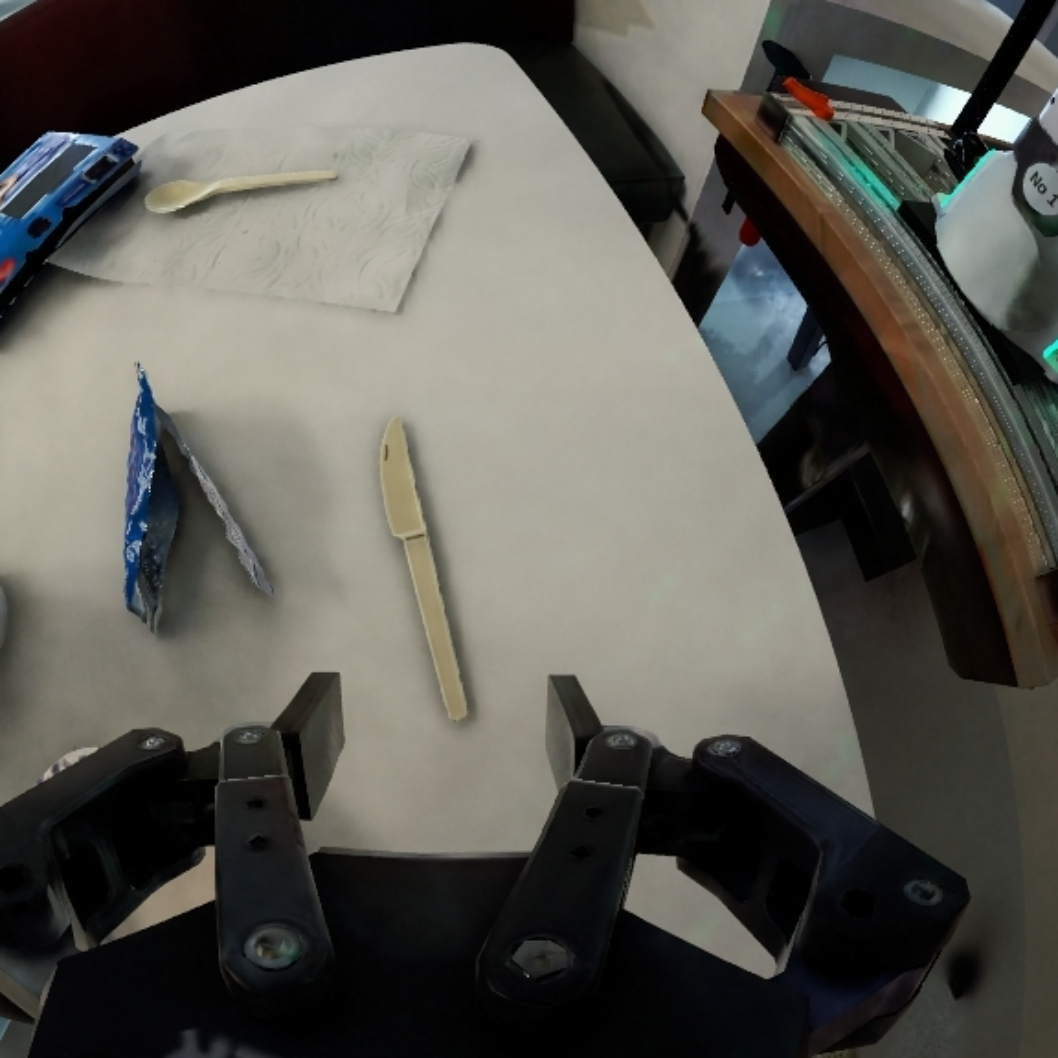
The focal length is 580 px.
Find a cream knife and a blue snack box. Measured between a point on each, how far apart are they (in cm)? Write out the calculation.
Cream knife: pixel (399, 498), depth ≈ 26.7 cm
Blue snack box: pixel (68, 190), depth ≈ 31.0 cm
Gap in the image plane ≈ 36.1 cm
Depth gap = 31.0 - 26.7 = 4.3 cm
Straight-line distance = √(gap in the image plane² + depth gap²) = √(36.1² + 4.3²) = 36.4 cm
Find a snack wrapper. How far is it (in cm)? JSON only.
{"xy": [149, 539], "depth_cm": 26.2}
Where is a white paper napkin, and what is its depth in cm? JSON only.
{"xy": [327, 236], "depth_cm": 32.6}
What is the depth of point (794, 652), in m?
0.244
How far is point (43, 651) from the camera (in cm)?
24.9
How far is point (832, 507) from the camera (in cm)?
99.4
